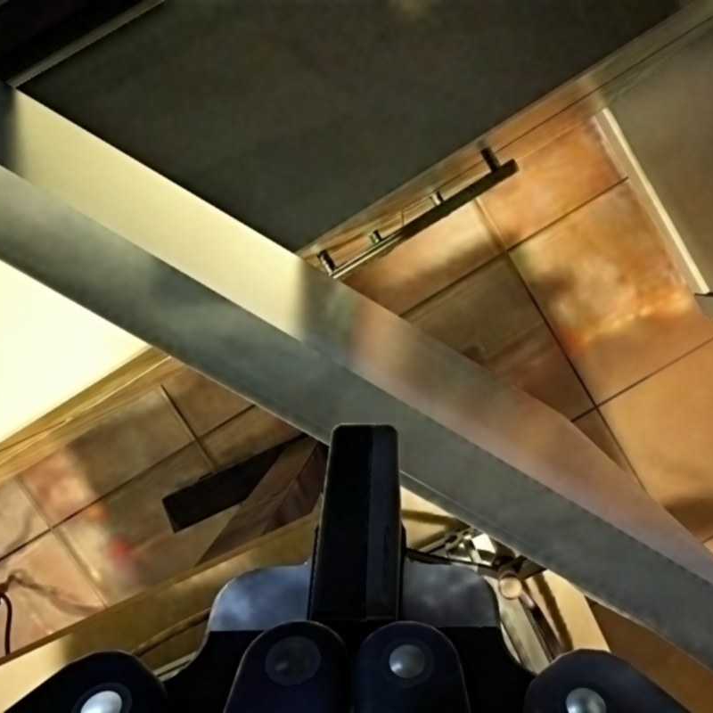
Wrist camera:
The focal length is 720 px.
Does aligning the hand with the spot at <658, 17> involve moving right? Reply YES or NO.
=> YES
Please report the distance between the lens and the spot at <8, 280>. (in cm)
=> 48.0 cm
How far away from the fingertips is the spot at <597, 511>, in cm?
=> 9.3 cm
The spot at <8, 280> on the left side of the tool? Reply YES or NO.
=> YES
